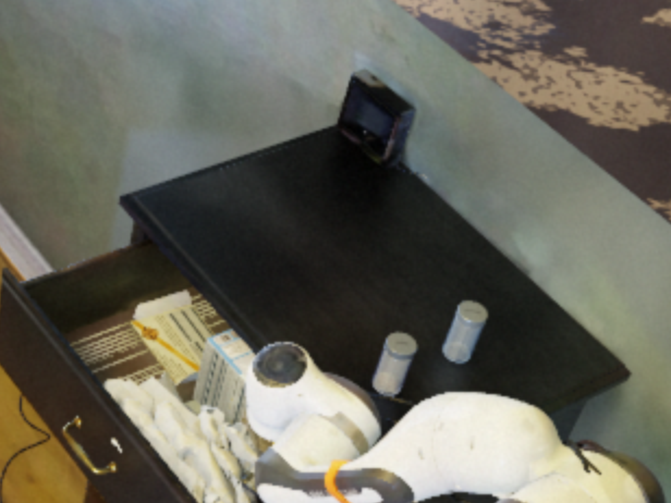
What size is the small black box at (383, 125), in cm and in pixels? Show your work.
Physical span ≈ 13.2 cm
Edges: (346, 94), (404, 143)
Span in the image = √((404 - 346)² + (143 - 94)²) = 76 px
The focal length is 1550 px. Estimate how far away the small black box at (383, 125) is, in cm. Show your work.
Distance = focal length × physical span / span in the image = 1550 × 13.2 / 76 = 269.2 cm
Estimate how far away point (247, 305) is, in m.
2.333
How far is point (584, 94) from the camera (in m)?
2.210
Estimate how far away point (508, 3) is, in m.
2.280
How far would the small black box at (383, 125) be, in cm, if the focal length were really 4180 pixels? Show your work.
Distance = focal length × physical span / span in the image = 4180 × 13.2 / 76 = 726.0 cm
